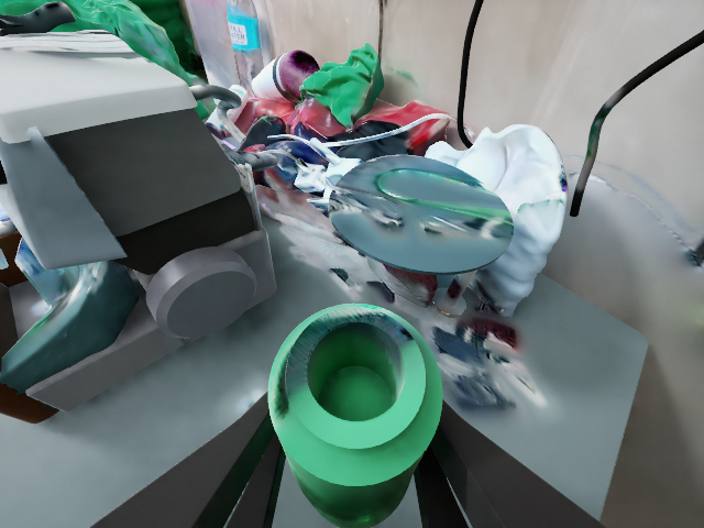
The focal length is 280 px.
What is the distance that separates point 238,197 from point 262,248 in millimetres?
54

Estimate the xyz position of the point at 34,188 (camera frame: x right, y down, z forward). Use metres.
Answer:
(-0.153, -0.036, 0.133)

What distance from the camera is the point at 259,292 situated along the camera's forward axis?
289mm

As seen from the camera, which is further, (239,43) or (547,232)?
(239,43)

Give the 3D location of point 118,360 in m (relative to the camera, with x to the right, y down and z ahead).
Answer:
(-0.187, 0.077, 0.220)

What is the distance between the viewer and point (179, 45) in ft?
2.61

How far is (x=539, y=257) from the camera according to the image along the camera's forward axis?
0.842ft

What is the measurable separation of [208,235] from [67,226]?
8.0 centimetres

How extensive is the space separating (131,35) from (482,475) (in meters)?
0.73

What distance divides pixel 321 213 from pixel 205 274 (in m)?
0.21

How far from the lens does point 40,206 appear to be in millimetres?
139

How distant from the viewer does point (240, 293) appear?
225 mm

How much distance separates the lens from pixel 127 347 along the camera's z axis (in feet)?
0.72

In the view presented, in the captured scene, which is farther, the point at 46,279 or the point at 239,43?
the point at 239,43

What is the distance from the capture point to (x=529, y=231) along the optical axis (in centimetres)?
25.0

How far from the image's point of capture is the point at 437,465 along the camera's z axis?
85 millimetres

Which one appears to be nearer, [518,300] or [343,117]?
[518,300]
